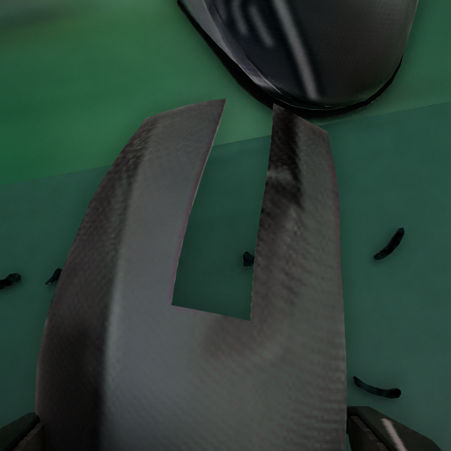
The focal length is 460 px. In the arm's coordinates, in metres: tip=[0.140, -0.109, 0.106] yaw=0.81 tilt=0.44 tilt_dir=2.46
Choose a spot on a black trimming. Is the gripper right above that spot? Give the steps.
Black trimming: pixel (397, 394)
Going straight down, the gripper lands at: (208, 383)
Offset right in the image: about 0.051 m
Offset up in the image: about -0.003 m
Image right, in the arm's axes = (cos(yaw), sin(yaw)) = (cos(0.81), sin(0.81)) = (0.689, 0.724)
Image up, in the arm's axes = (-sin(yaw), cos(yaw)) = (-0.724, 0.689)
Move = offset right * image right + offset up * image up = 0.051 * (0.689, 0.724) + (-0.003) * (-0.724, 0.689) = (0.037, 0.035) m
Goal = tip + move = (0.140, -0.109) + (0.037, 0.035) = (0.177, -0.074) m
Distance to move = sqrt(0.037^2 + 0.035^2) = 0.051 m
Lined up (within 0.02 m)? 0.051 >= 0.02, so no
